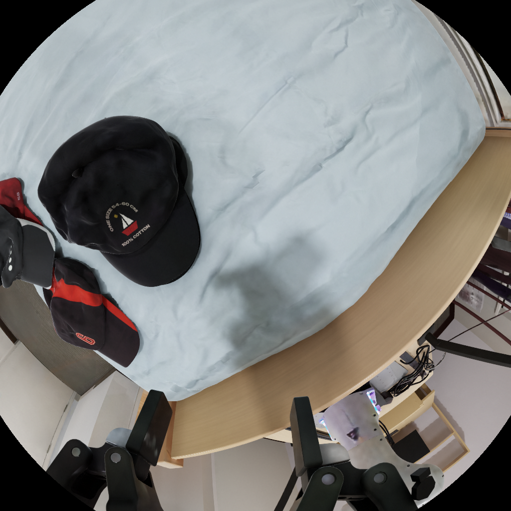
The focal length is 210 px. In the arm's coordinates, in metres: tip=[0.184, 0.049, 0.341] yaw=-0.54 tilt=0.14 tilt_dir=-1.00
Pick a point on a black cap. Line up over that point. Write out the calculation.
Black cap: at (127, 165)
Where the gripper would land: (226, 249)
Gap right in the image ≈ -0.113 m
Gap up in the image ≈ 0.135 m
Image right, in the arm's axes = (cos(yaw), sin(yaw)) = (cos(-0.54), sin(-0.54)) = (0.858, -0.514)
Image up, in the arm's axes = (-sin(yaw), cos(yaw)) = (0.514, 0.858)
Move = gap right * image right + gap up * image up = -0.113 * (0.858, -0.514) + 0.135 * (0.514, 0.858) = (-0.028, 0.174) m
Goal = tip + move = (0.184, 0.049) + (-0.028, 0.174) = (0.156, 0.223) m
Distance to move = sqrt((-0.028)^2 + 0.174^2) = 0.176 m
Lined up before the move (within 0.02 m)? 0.176 >= 0.02, so no
